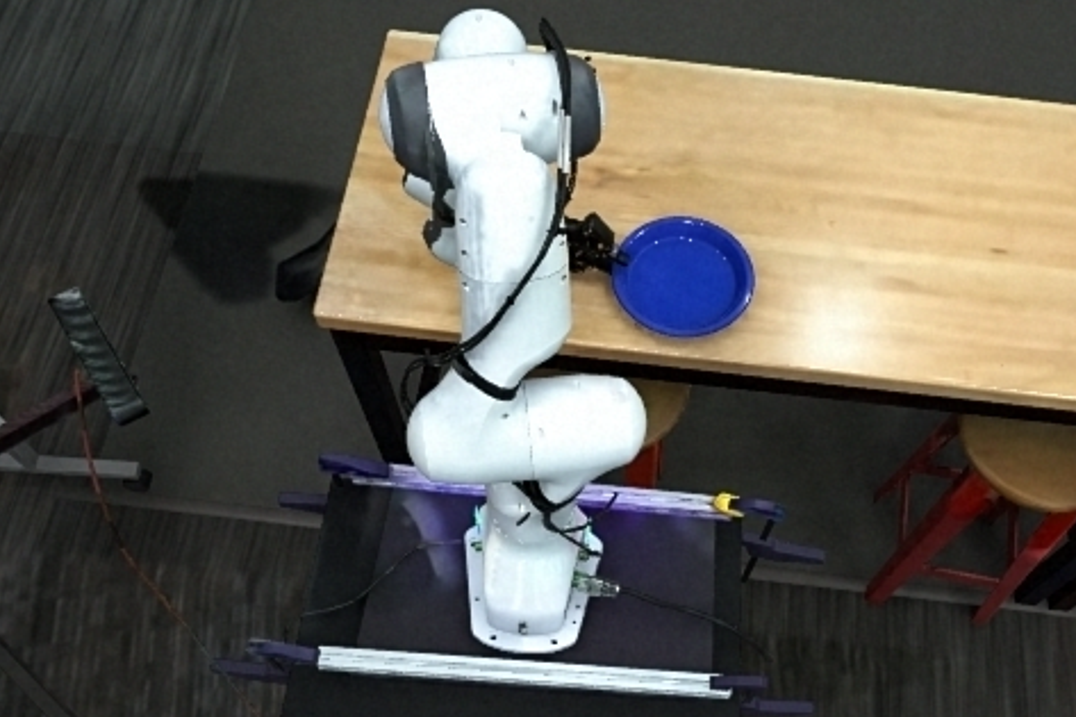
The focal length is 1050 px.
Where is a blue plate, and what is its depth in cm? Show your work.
Location: (669, 276)
Endpoints: (611, 276), (755, 276)
Apparent span = 755 − 611 = 144 px
Physical span ≈ 22.2 cm
Distance = focal length × physical span ÷ apparent span = 1050 × 22.2 ÷ 144 = 161.9 cm
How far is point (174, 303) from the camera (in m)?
2.744
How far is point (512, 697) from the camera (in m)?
1.388
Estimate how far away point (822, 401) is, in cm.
271.8
